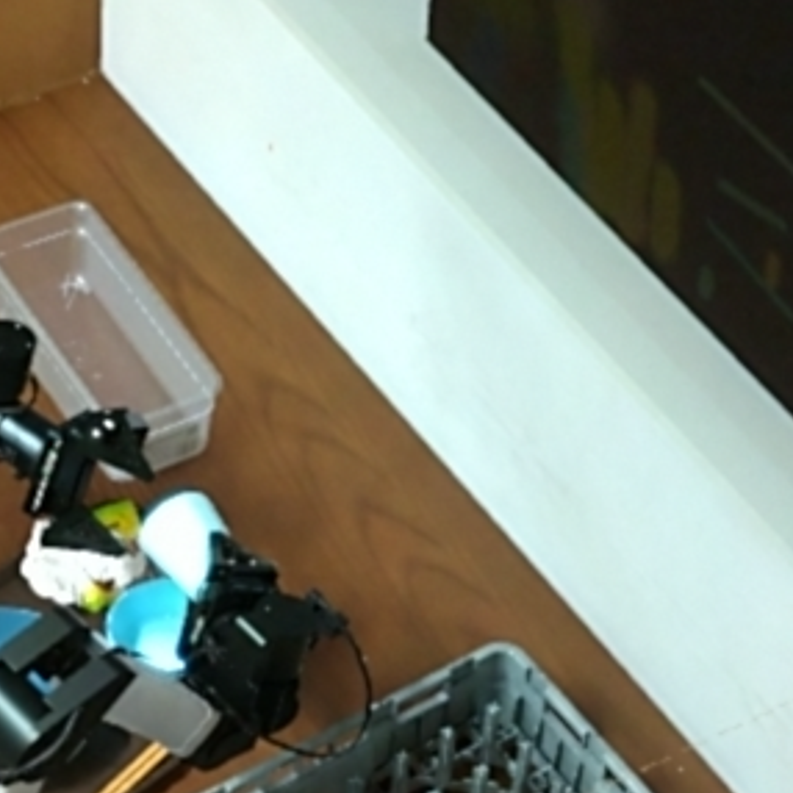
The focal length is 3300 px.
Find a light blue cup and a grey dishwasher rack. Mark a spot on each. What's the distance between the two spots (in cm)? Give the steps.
Light blue cup: at (176, 519), depth ≈ 307.0 cm
Grey dishwasher rack: at (486, 689), depth ≈ 320.1 cm
Gap across the image ≈ 32.9 cm
Depth gap = 320.1 − 307.0 = 13.1 cm
Distance = √(gap across the image² + depth gap²) = √(32.9² + 13.1²) = 35.4 cm
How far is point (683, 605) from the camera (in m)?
3.17
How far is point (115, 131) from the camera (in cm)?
377.0
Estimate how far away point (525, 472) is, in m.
3.33
